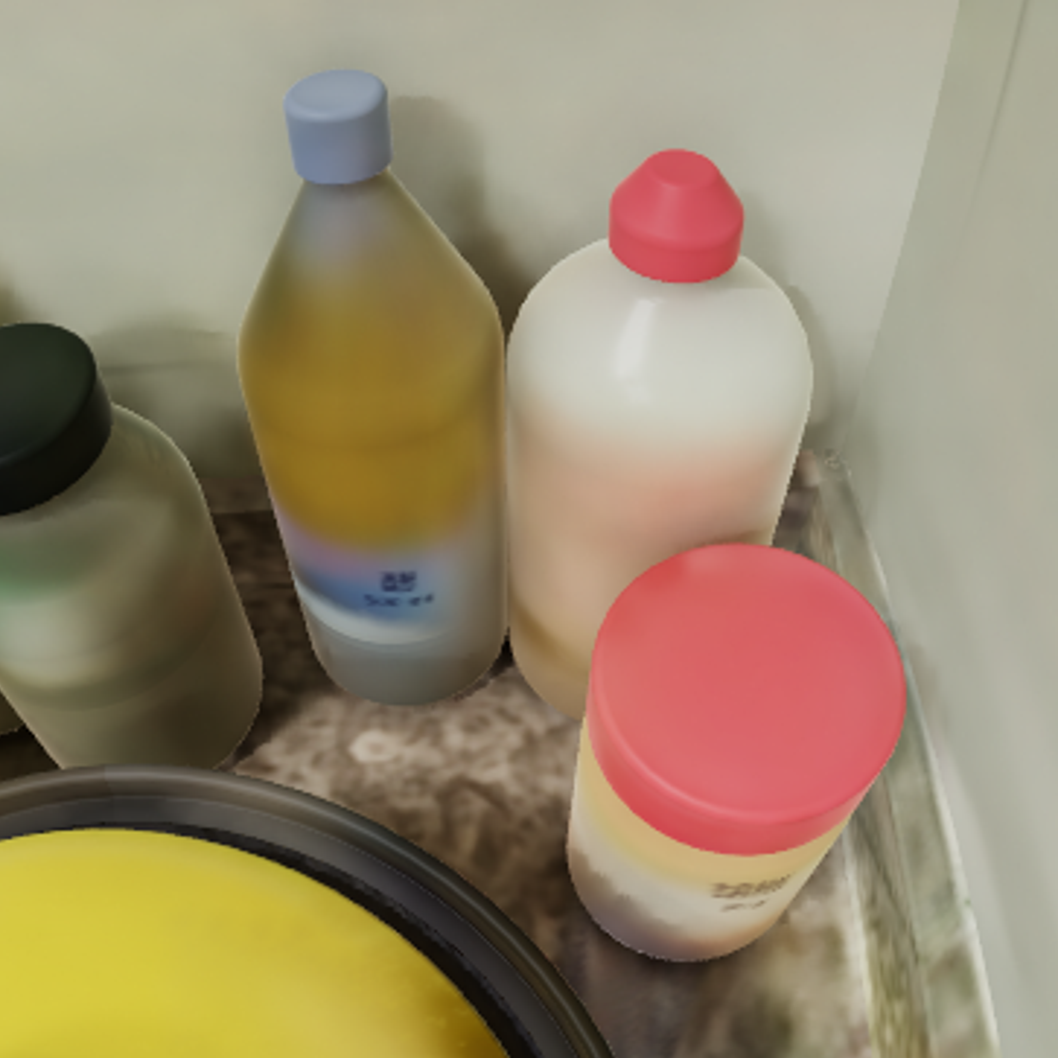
0.04m wide hole, the blue-capped bottle at 380,459 pass or not
(A) Yes
(B) No
Answer:
(B)
How far is the blue-capped bottle at 380,459 from where the picture was taken?
(A) 0.02m
(B) 0.05m
(C) 0.25m
(D) 0.12m
Answer:
(C)
What's the spatial distance between the blue-capped bottle at 380,459 and the dark-lidded container at 112,520?
(A) 0.15m
(B) 0.07m
Answer:
(B)
